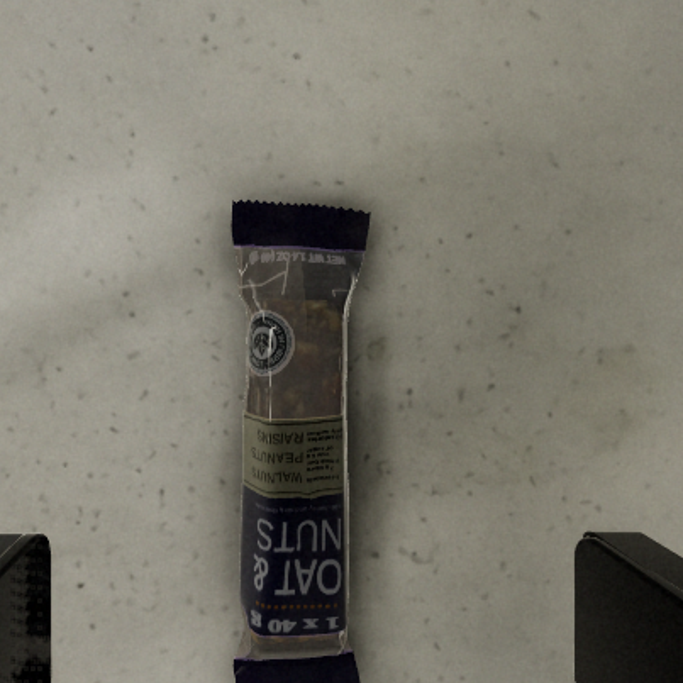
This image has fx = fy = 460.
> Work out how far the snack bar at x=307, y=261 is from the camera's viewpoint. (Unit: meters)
~0.146 m
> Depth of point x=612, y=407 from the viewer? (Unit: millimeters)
~197 mm
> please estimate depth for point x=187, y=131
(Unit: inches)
~5.7 in
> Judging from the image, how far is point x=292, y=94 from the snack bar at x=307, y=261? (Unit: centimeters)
~6.1 cm
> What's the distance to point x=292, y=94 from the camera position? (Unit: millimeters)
~154 mm
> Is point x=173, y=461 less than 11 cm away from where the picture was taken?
Nope
